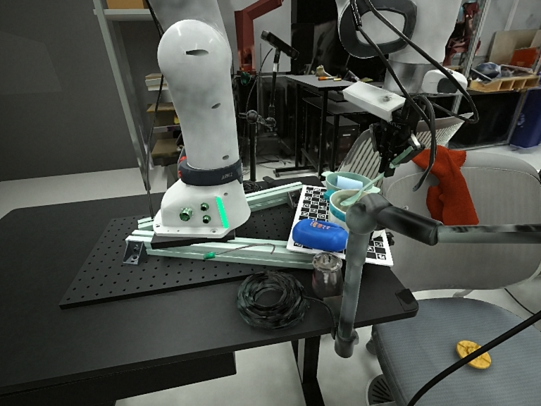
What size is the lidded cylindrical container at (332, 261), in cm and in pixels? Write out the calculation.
True size ≈ 5.3 cm
Opposite edges: (312, 262), (342, 262)
Size in the image = 342 - 312 = 30 px
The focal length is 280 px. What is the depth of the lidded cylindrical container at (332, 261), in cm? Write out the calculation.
Depth = focal length * true size / size in the image = 280 * 5.3 / 30 = 49.5 cm
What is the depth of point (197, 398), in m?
1.083
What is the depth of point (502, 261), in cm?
79.7
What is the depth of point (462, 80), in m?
0.449
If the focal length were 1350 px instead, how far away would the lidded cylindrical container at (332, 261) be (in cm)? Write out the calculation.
Depth = focal length * true size / size in the image = 1350 * 5.3 / 30 = 238.5 cm
